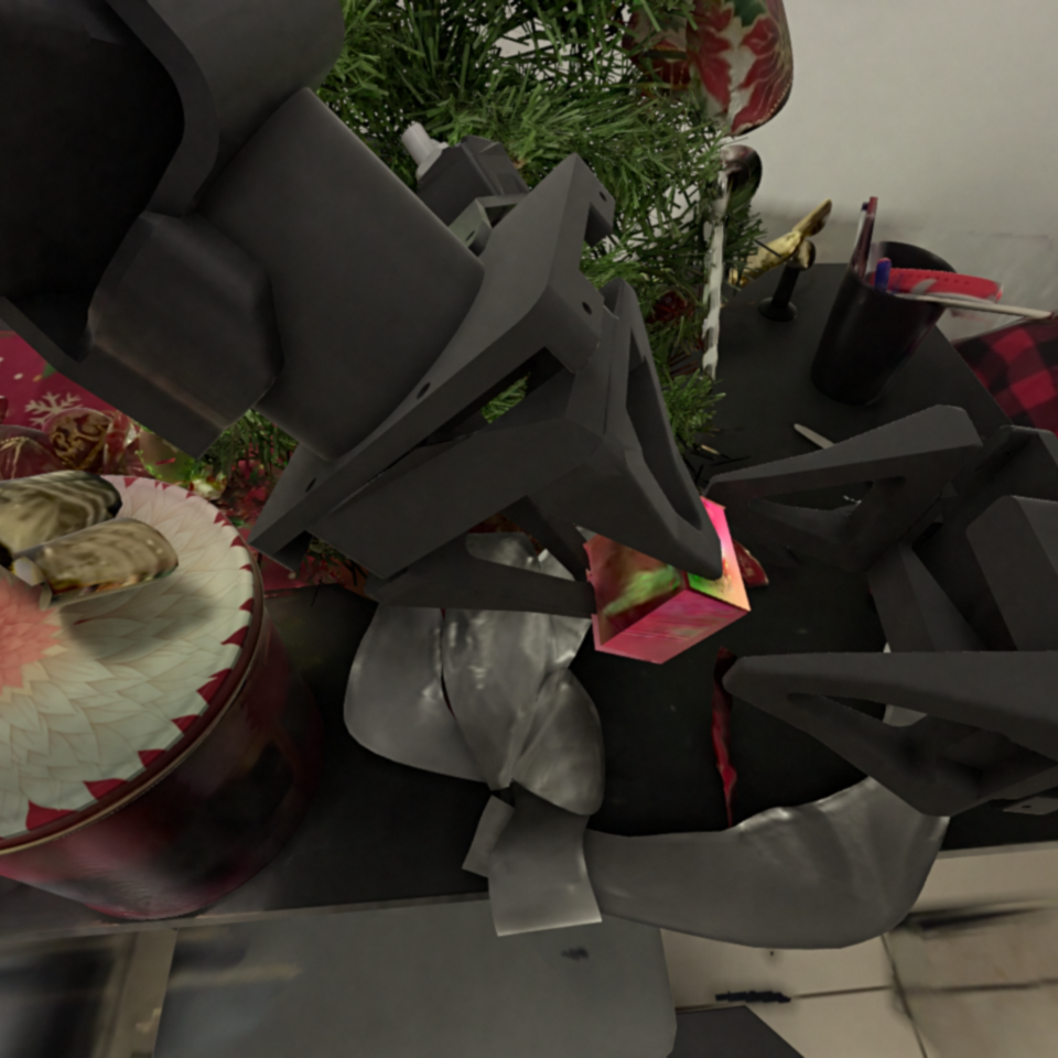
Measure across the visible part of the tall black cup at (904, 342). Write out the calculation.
Physical span ≈ 13.5 cm
Endpoints: (864, 405), (953, 268)
Span in pixels = sqrt((953 - 864)^2 + (405 - 268)^2) = 163 px
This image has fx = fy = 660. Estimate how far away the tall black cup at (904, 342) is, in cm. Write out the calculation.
Distance from the camera = focal length * physical span / span in pixels = 660 * 13.5 / 163 = 54.7 cm
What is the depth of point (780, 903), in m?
0.348
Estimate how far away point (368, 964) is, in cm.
58.4
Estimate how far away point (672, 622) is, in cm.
18.6
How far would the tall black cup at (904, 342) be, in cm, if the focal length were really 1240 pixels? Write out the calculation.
Distance from the camera = focal length * physical span / span in pixels = 1240 * 13.5 / 163 = 102.7 cm
